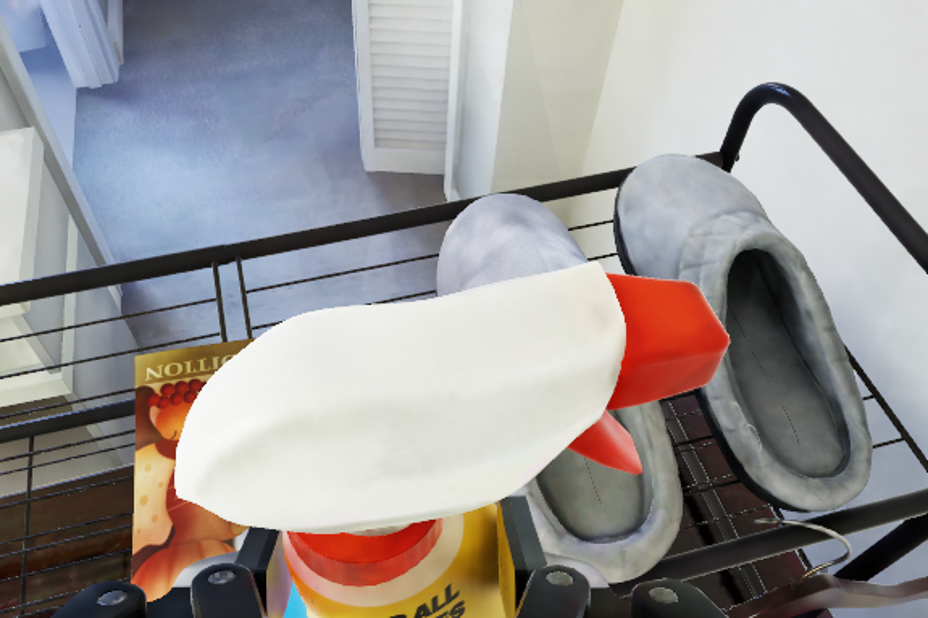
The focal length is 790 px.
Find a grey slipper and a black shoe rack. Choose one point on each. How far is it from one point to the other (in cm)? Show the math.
Grey slipper: pixel (773, 442), depth ≈ 44.4 cm
Black shoe rack: pixel (39, 286), depth ≈ 54.2 cm
Gap across the image ≈ 47.0 cm
Depth gap = 54.2 - 44.4 = 9.8 cm
Straight-line distance = sqrt(gap across the image^2 + depth gap^2) = sqrt(47.0^2 + 9.8^2) = 48.0 cm
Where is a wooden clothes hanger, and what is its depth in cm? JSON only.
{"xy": [744, 613], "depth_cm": 48.5}
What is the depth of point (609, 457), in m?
0.161
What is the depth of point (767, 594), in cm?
48.0
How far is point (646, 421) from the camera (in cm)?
42.3
